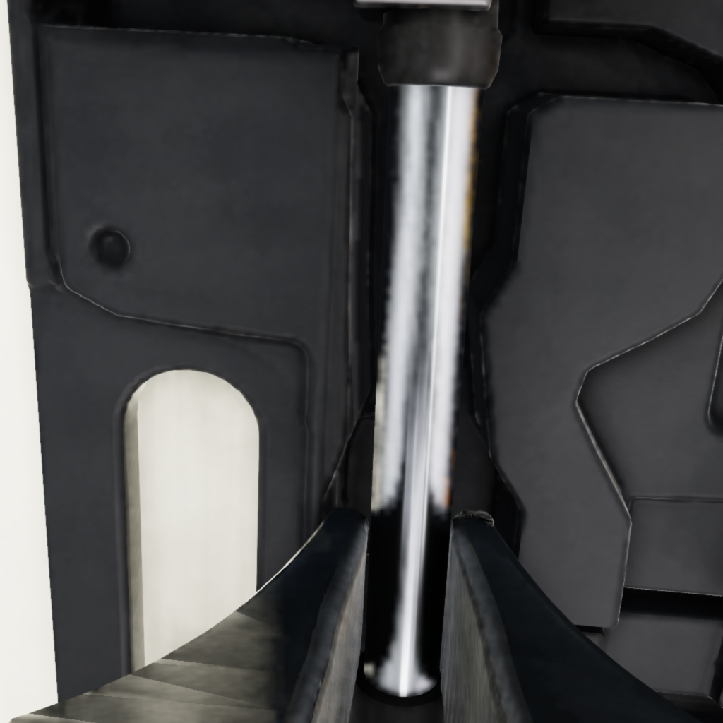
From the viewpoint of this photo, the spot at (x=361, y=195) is 4.9 inches away.
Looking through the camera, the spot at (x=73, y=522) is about 5.2 inches away.
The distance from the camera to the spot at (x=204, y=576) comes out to 6.6 inches.
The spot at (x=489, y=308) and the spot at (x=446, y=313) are 0.9 inches apart.
